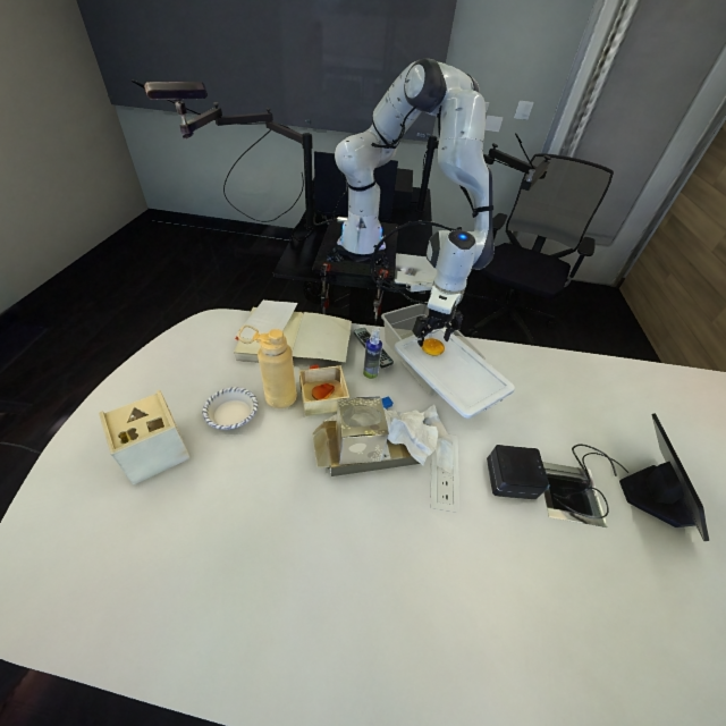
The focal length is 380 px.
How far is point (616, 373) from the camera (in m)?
1.347
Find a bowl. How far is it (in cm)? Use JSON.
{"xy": [222, 412], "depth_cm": 111.3}
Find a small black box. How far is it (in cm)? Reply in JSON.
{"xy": [506, 464], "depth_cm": 97.5}
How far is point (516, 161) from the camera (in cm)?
142.2
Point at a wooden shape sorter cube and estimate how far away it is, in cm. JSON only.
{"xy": [152, 418], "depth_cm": 92.9}
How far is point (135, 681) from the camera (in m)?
0.682
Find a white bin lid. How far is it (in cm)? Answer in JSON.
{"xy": [472, 391], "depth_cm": 108.2}
